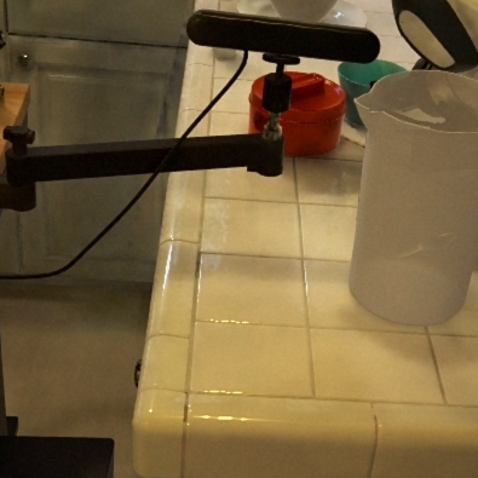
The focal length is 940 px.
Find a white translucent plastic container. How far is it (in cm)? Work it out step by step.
Location: (398, 266)
Endpoints: (409, 325), (473, 79)
Size in pixels = sqrt((473 - 409)^2 + (325 - 79)^2) = 254 px
True size ≈ 23.3 cm
Distance from the camera = focal length * true size / size in pixels = 940 * 23.3 / 254 = 86.2 cm
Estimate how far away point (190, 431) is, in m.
0.745
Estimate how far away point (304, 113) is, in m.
1.112
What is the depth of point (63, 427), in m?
2.014
